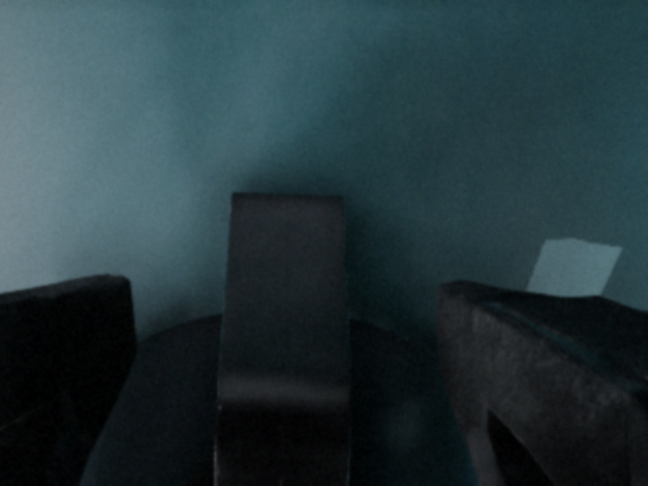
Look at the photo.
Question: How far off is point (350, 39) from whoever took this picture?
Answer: Point (350, 39) lies at roughly 12.5 cm from the camera.

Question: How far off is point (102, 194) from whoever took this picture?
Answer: Point (102, 194) lies at roughly 14.1 cm from the camera.

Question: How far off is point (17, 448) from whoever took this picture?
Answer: Point (17, 448) lies at roughly 10.5 cm from the camera.

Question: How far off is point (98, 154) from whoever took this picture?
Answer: Point (98, 154) lies at roughly 13.6 cm from the camera.

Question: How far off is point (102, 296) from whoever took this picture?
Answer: Point (102, 296) lies at roughly 11.6 cm from the camera.

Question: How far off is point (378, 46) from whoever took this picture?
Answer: Point (378, 46) lies at roughly 12.5 cm from the camera.

